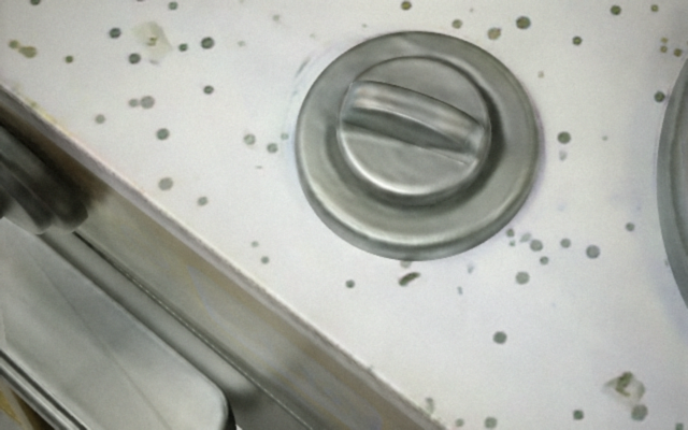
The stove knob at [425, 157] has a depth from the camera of 0.480 m.
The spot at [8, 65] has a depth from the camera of 0.507 m.
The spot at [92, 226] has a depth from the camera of 0.575 m.
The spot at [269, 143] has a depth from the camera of 0.496 m.
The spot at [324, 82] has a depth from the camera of 0.494 m.
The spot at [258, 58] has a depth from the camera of 0.504 m.
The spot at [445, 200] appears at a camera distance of 0.481 m.
